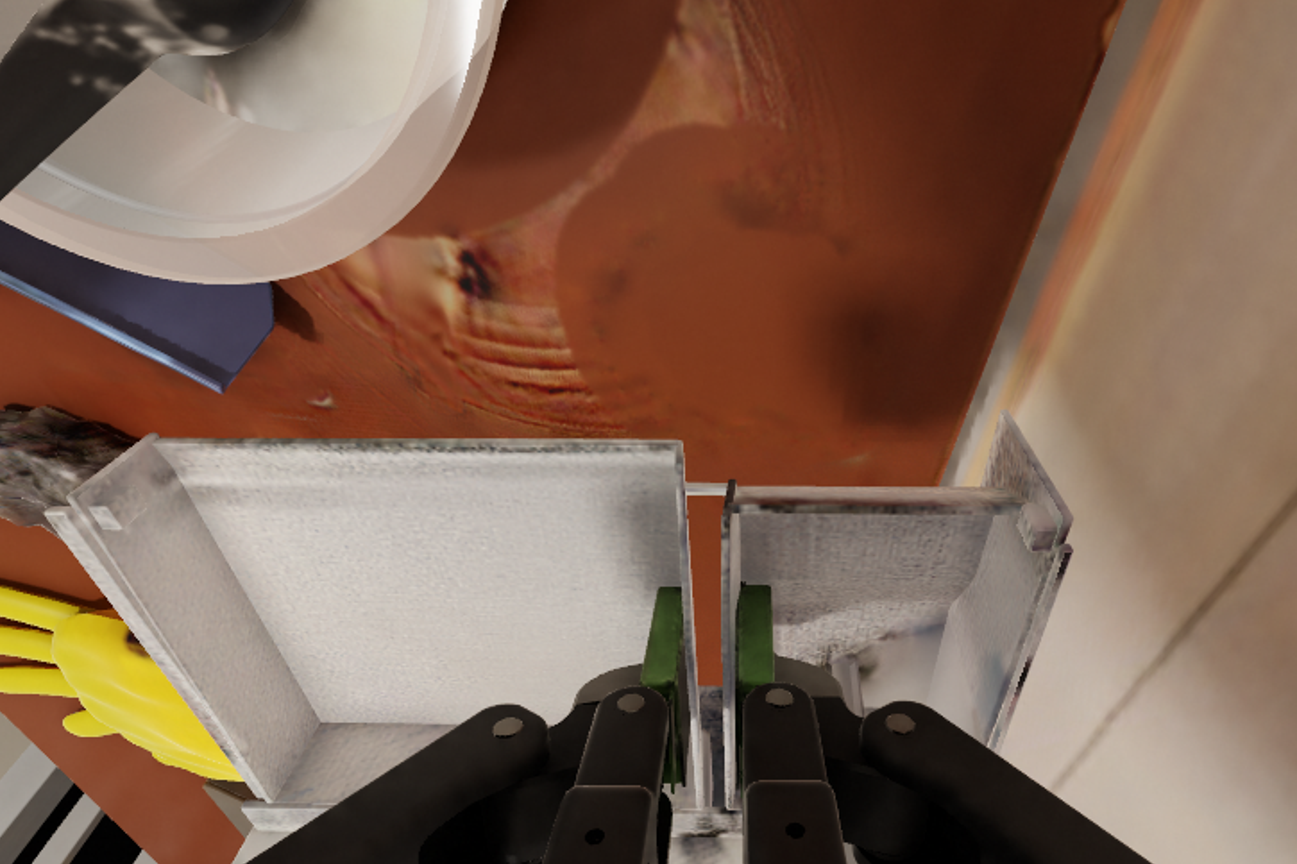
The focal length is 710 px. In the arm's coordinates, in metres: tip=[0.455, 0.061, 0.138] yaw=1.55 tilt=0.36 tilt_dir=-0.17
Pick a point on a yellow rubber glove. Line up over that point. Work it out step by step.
Yellow rubber glove: at (115, 686)
Going straight down, the gripper lands at: (737, 379)
Offset right in the image ≈ -0.300 m
Offset up in the image ≈ -0.170 m
Image right, in the arm's axes = (cos(yaw), sin(yaw)) = (cos(1.55), sin(1.55)) = (0.021, 1.000)
Image up, in the arm's axes = (-sin(yaw), cos(yaw)) = (-1.000, 0.021)
Move = offset right × image right + offset up × image up = -0.300 × (0.021, 1.000) + (-0.170) × (-1.000, 0.021) = (0.164, -0.304) m
Goal = tip + move = (0.455, 0.061) + (0.164, -0.304) = (0.619, -0.243) m
Length of the move = √(0.164² + (-0.304)²) = 0.345 m
Lined up before the move (within 0.02 m)? 0.345 ≥ 0.02, so no
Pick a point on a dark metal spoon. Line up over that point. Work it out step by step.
Dark metal spoon: at (93, 2)
Going straight down, the gripper lands at: (737, 379)
Offset right in the image ≈ -0.120 m
Offset up in the image ≈ 0.112 m
Image right, in the arm's axes = (cos(yaw), sin(yaw)) = (cos(1.55), sin(1.55)) = (0.021, 1.000)
Image up, in the arm's axes = (-sin(yaw), cos(yaw)) = (-1.000, 0.021)
Move = offset right × image right + offset up × image up = -0.120 × (0.021, 1.000) + 0.112 × (-1.000, 0.021) = (-0.115, -0.118) m
Goal = tip + move = (0.455, 0.061) + (-0.115, -0.118) = (0.340, -0.057) m
Length of the move = √((-0.115)² + (-0.118)²) = 0.165 m
Lined up before the move (within 0.02 m)? 0.165 ≥ 0.02, so no
